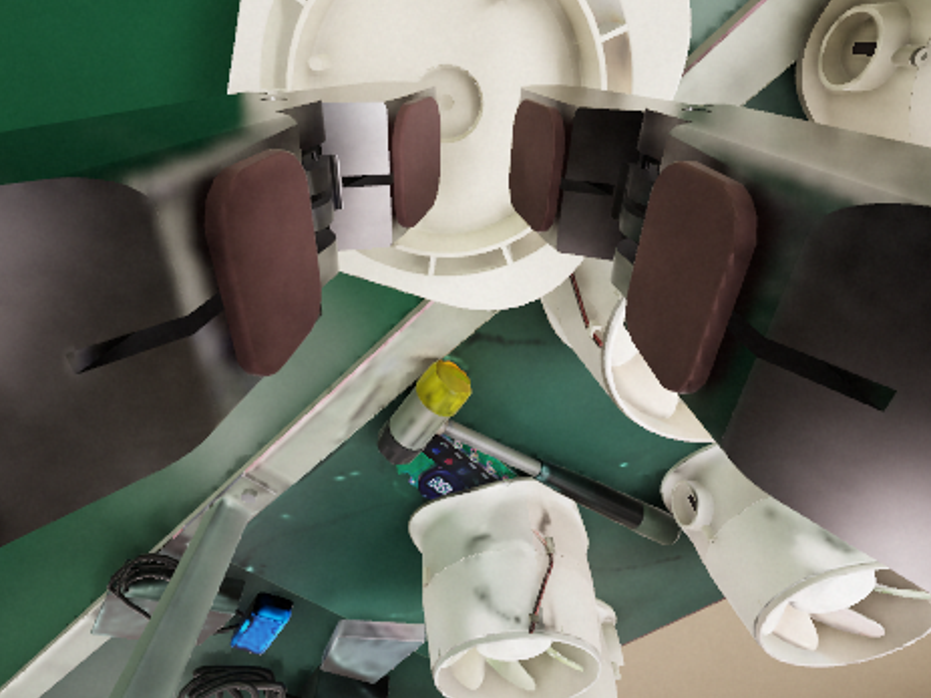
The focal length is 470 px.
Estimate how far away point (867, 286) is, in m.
0.04
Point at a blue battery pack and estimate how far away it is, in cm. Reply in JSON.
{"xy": [270, 610], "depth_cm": 43.3}
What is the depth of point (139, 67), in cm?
23.9
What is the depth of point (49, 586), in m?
0.45
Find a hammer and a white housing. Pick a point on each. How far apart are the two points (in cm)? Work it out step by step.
Hammer: at (431, 421), depth ≈ 30.0 cm
White housing: at (511, 610), depth ≈ 29.5 cm
Difference in the image plane ≈ 12.8 cm
Depth difference = 30.0 − 29.5 = 0.5 cm
Total distance = √(difference in the image plane² + depth difference²) = √(12.8² + 0.5²) = 12.8 cm
